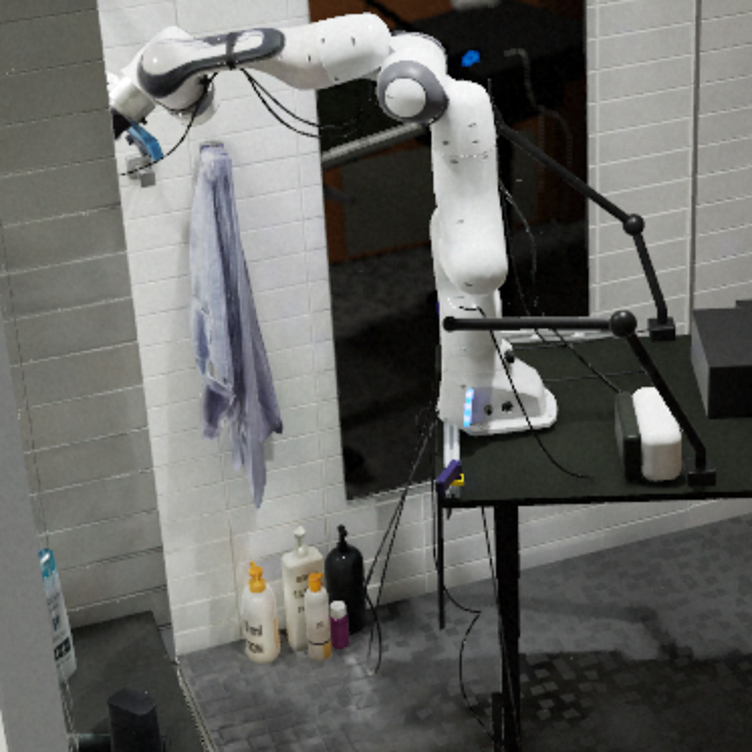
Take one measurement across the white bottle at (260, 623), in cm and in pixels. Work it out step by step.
Physical size ~ 23.6 cm
Edges: (254, 562), (264, 662)
Size in pixels = sqrt((264 - 254)**2 + (662 - 562)**2) = 100 px
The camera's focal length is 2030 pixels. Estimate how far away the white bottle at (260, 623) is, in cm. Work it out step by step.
Distance = focal length * physical size / size in pixels = 2030 * 23.6 / 100 = 479.1 cm
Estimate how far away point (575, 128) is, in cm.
441.5
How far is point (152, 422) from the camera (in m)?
4.37
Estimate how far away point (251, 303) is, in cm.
429.8
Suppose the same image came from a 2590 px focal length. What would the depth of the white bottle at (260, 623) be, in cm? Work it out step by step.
Distance = focal length * physical size / size in pixels = 2590 * 23.6 / 100 = 611.2 cm
